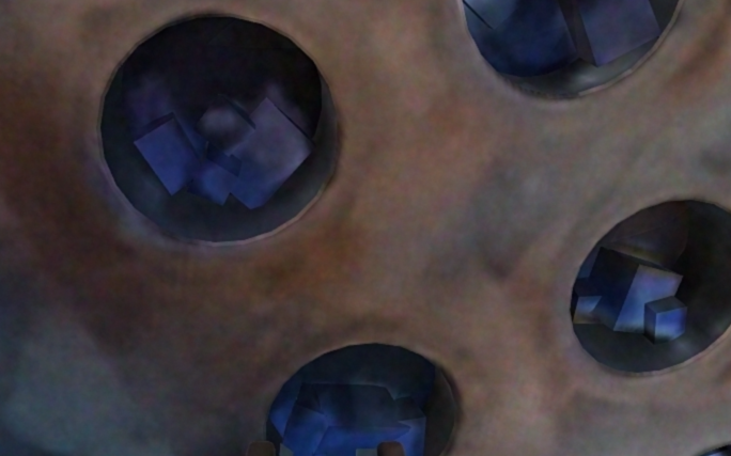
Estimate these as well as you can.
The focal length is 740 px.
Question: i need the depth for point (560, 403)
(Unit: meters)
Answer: ~0.136 m

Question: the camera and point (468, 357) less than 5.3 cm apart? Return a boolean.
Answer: false

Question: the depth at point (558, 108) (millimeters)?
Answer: ~112 mm

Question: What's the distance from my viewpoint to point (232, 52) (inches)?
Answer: ~4.6 in

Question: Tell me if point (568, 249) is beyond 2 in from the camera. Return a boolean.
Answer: true

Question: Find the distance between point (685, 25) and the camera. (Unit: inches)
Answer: ~4.4 in

